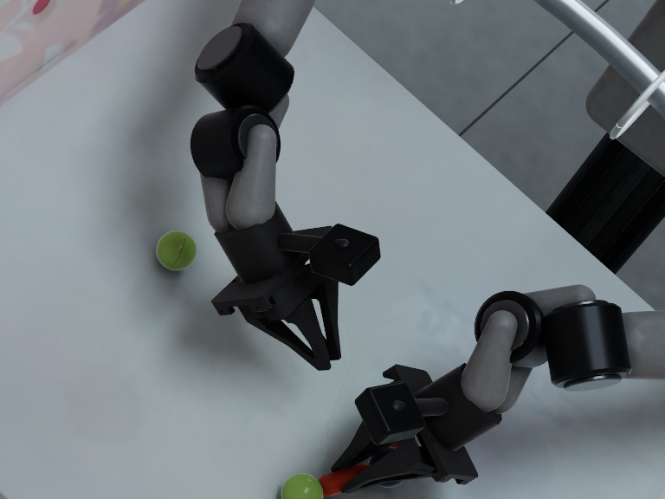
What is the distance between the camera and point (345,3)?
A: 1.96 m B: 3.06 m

B

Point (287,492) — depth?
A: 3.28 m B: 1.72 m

B

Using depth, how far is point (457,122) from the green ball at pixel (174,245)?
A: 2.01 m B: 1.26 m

B

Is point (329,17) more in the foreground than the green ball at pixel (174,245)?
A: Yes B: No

B

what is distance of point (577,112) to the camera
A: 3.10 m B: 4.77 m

A

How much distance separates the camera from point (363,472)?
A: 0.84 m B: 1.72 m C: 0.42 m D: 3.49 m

B

